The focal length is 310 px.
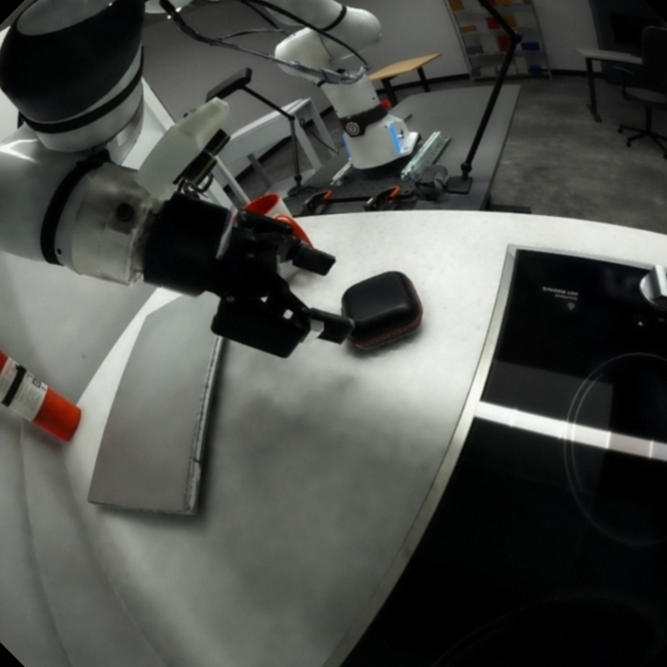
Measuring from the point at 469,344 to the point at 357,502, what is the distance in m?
0.16

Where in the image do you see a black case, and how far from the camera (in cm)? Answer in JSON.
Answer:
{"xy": [393, 297], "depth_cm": 27.1}

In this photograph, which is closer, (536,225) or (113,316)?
(536,225)

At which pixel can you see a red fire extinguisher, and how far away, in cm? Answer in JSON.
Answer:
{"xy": [24, 403], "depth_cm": 36.4}

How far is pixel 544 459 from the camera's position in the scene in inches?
6.43

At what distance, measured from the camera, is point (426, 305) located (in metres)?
0.29

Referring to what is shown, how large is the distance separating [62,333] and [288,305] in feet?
2.18

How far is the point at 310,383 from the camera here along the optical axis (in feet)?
0.97

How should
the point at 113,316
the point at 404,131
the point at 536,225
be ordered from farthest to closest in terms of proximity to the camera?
1. the point at 404,131
2. the point at 113,316
3. the point at 536,225

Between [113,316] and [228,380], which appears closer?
[228,380]

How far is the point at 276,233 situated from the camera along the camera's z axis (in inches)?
10.26

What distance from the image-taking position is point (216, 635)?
0.539 ft

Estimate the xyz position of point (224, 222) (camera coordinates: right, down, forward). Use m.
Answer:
(-0.075, -0.076, 0.198)

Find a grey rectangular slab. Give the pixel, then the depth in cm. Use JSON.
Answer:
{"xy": [176, 411], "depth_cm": 31.9}

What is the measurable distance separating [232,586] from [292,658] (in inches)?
3.19

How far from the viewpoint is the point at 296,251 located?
289mm

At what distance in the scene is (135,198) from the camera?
0.522 feet

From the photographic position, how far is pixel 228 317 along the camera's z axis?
0.605ft

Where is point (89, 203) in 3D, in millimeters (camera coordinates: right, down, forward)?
(-154, -82, 144)

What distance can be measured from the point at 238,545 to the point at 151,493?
11.8cm
